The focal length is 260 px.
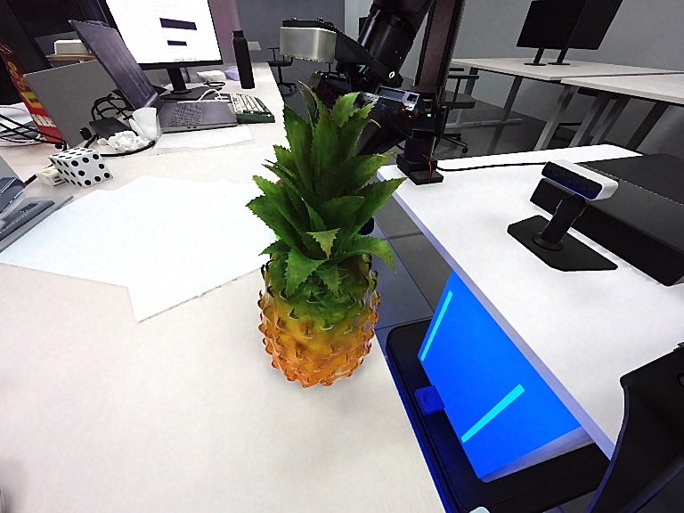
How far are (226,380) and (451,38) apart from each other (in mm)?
594

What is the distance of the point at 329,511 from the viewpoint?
17.4cm

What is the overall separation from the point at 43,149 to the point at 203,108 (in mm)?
474

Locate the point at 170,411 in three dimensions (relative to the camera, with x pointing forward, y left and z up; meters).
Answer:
(0.219, 0.146, -0.131)

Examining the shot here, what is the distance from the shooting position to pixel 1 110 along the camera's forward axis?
3.249 feet

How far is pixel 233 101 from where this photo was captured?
98.7 cm

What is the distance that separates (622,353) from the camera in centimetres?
26.3

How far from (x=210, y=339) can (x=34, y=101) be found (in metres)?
0.88

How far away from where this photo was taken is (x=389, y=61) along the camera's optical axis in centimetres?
27.5

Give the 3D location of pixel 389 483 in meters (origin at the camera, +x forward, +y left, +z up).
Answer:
(0.185, -0.034, -0.163)

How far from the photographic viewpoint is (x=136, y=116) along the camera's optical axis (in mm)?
717

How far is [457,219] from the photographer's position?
1.464 feet

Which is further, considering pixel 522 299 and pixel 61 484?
pixel 522 299

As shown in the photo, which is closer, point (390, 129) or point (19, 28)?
point (390, 129)

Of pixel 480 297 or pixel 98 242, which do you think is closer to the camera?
pixel 480 297

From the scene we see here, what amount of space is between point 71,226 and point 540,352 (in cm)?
67.4

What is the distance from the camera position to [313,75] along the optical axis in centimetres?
33.1
